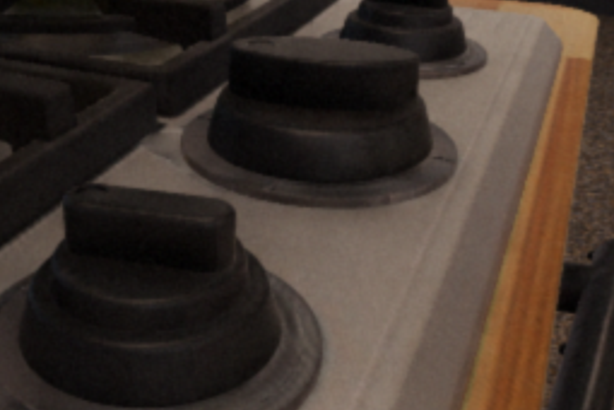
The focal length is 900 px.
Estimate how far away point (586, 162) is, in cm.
157.6
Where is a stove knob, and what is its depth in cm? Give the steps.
Location: (155, 297)
Endpoints: (29, 285), (281, 316)
Apparent size = √((281 − 29)² + (316 − 285)²) = 254 px
Real size ≈ 3.4 cm
Distance from the camera = focal length × real size / apparent size = 900 × 3.4 / 254 = 12.0 cm
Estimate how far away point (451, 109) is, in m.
0.217
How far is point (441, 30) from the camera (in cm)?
24.4
